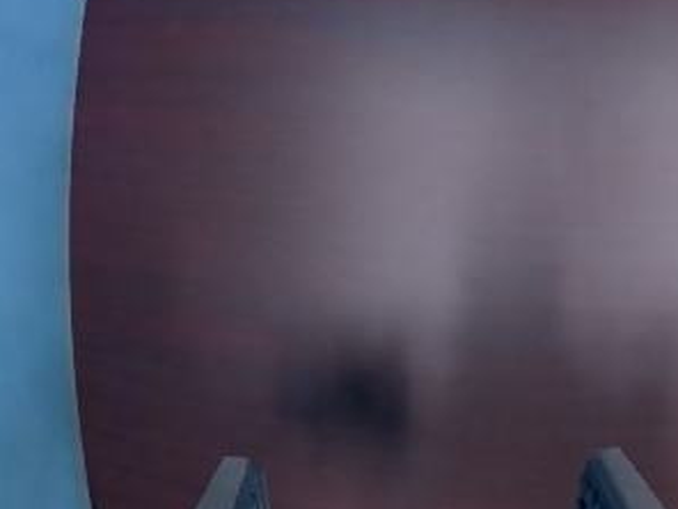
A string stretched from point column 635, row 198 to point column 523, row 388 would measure 70 mm.
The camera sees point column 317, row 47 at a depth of 173 mm.
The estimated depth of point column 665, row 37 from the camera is 152 mm.
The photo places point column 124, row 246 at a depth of 195 mm.
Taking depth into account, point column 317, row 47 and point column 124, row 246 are 96 mm apart.
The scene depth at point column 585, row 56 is 158 mm.
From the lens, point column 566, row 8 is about 156 mm away.
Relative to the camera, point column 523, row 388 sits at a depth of 176 mm.
